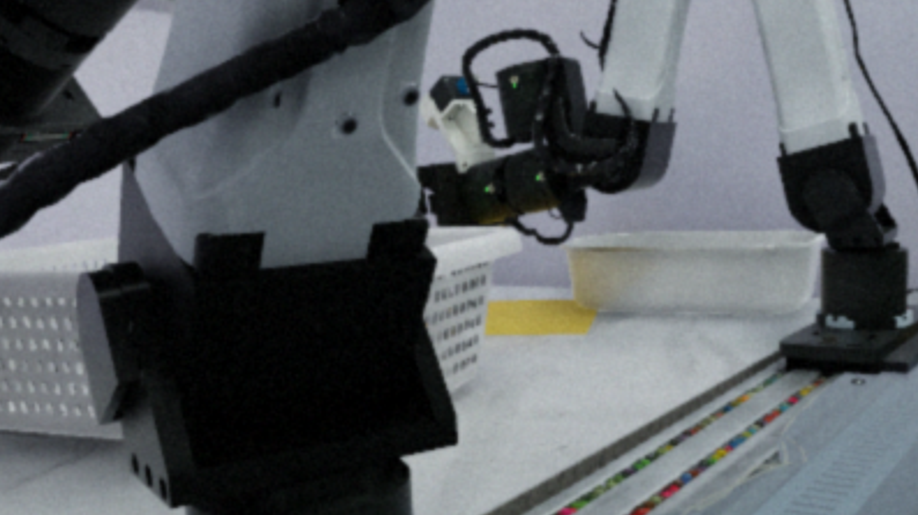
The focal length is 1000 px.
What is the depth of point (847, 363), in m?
0.700
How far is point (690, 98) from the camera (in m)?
1.155
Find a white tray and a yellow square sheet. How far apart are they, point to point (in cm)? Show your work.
White tray: at (715, 255), depth ≈ 93.9 cm
Yellow square sheet: at (505, 312), depth ≈ 102.5 cm
Gap in the image plane ≈ 20.2 cm
Depth gap = 102.5 - 93.9 = 8.6 cm
Straight-line distance = √(gap in the image plane² + depth gap²) = √(20.2² + 8.6²) = 22.0 cm
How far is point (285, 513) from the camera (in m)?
0.252
